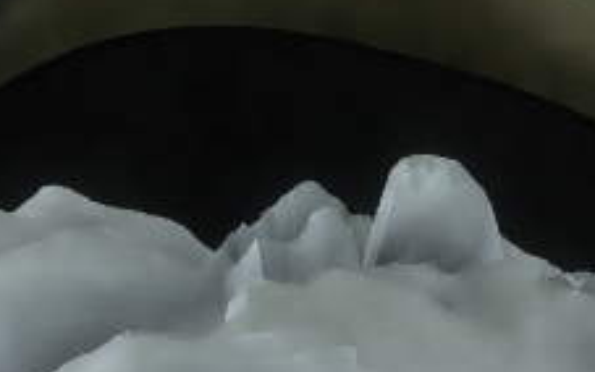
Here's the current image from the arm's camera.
What distance separates point (515, 113) from the camera?
1: 2.1 inches
2: 5.3 inches
3: 1.3 inches
4: 3.4 inches
2
How far off is point (410, 354) from whoever took this picture?
1: 0.6 inches
2: 1.0 inches
3: 1.5 inches
4: 2.2 inches
4
What depth would a depth sensor at the camera report for point (515, 69)?
1: 6.4 inches
2: 11.8 inches
1
How far from the camera would you say point (491, 323) is?
1: 2.5 inches
2: 1.4 inches
3: 4.6 inches
1
Is point (577, 344) nearer than 4.5 inches to the camera or not?
1: Yes
2: No
1
